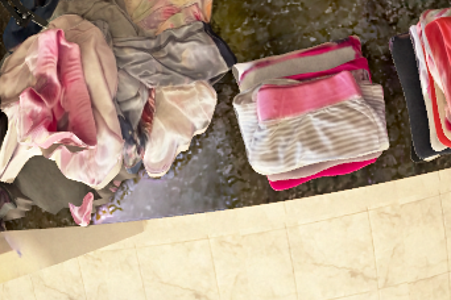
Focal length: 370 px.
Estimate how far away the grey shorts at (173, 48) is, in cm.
65.7
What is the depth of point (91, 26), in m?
0.563
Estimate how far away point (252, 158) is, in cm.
54.7
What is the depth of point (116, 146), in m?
0.571
